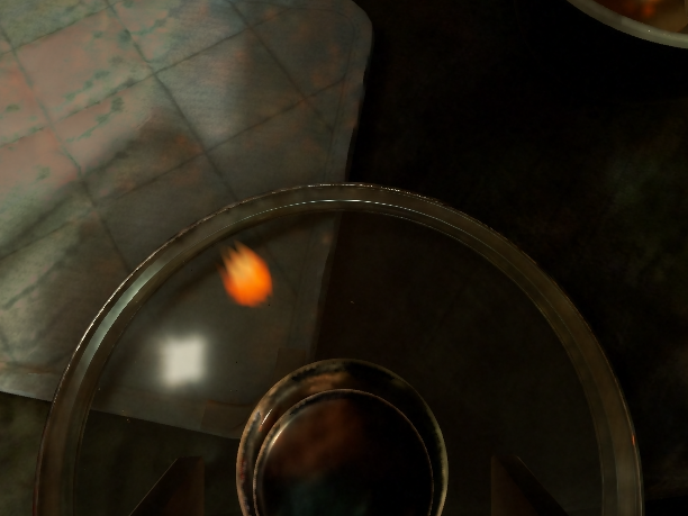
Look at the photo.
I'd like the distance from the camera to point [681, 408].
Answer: Somewhere near 16.6 cm.
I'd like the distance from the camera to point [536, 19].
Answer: Somewhere near 17.1 cm.
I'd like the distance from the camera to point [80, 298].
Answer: Somewhere near 17.7 cm.
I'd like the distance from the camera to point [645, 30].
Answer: Somewhere near 14.1 cm.
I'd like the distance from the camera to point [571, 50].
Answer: Somewhere near 16.6 cm.
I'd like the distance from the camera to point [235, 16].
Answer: Somewhere near 22.5 cm.
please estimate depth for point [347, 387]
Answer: 13.5 cm or so.
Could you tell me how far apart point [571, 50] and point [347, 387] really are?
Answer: It's about 14.1 cm.
